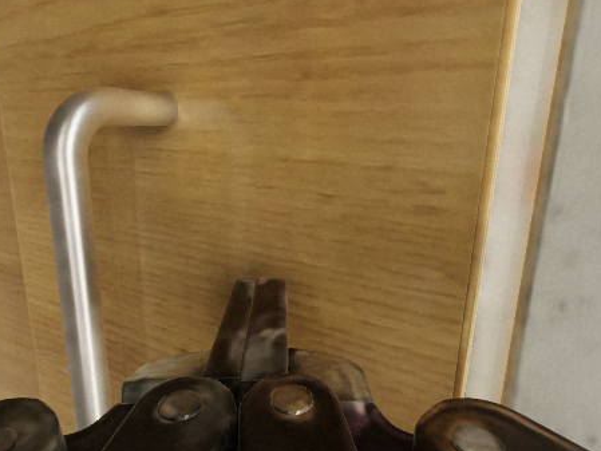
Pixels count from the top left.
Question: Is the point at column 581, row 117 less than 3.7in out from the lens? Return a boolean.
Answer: True

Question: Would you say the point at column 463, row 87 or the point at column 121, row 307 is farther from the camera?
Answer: It's the point at column 121, row 307.

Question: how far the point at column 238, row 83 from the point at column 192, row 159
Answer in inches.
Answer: Approximately 0.9in.

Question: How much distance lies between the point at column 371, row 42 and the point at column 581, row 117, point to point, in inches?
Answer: I'd say 1.4in.

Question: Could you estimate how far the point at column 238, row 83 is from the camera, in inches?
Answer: The point at column 238, row 83 sits about 3.4in away.

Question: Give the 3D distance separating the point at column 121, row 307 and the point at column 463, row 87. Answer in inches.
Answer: About 4.3in.

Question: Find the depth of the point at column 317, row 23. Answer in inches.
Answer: About 3.0in from the camera.

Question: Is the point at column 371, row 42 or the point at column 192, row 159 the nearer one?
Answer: The closer one is the point at column 371, row 42.

